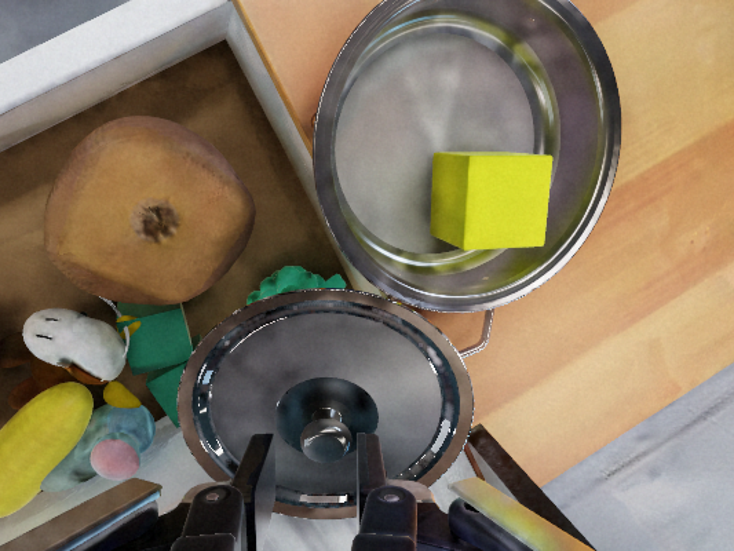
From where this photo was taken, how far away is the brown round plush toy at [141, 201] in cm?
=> 19.4
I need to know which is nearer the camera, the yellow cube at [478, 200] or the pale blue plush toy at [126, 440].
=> yellow cube
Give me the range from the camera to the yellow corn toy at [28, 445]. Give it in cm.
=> 23.2
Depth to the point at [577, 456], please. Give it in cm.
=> 24.3
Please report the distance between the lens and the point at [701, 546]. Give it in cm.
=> 19.3
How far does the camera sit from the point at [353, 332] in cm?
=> 16.8
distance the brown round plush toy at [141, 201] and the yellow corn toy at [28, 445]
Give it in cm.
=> 13.0
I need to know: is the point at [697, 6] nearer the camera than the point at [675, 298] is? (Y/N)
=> Y
